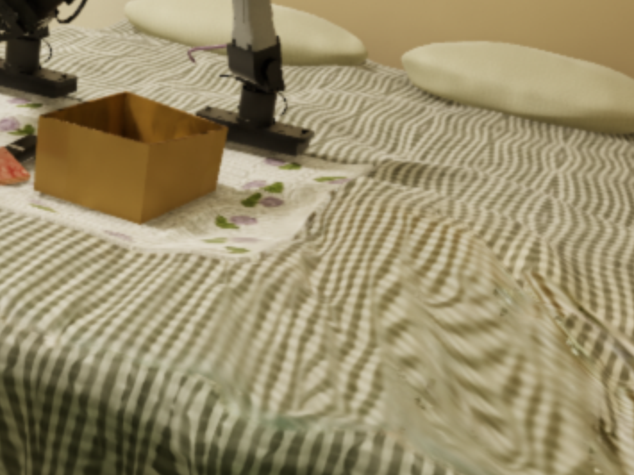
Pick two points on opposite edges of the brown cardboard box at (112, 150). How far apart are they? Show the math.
Actual span ≈ 28.5 cm
Edges: (37, 126), (215, 184)
Span in the image = √((215 - 37)² + (184 - 126)²) = 187 px
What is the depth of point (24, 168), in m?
1.503
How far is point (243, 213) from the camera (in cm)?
145.8
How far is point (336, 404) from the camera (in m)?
0.945
